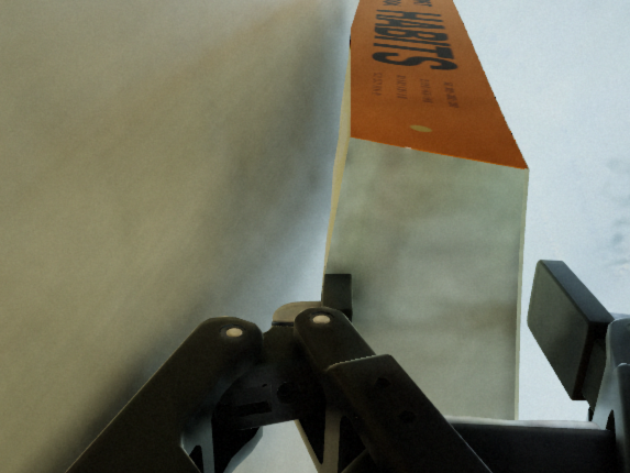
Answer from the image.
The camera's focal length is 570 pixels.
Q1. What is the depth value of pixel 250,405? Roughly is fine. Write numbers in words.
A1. Twelve centimetres

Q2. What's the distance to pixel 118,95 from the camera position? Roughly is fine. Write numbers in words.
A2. Ten centimetres

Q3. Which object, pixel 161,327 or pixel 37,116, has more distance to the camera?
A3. Pixel 161,327

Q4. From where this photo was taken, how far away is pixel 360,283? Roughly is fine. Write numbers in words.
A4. Fifteen centimetres

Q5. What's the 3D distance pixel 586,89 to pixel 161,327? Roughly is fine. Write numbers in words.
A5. Forty-one centimetres

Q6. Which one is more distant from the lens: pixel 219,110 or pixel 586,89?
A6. Pixel 586,89

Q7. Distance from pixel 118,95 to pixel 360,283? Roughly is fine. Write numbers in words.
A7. Eight centimetres

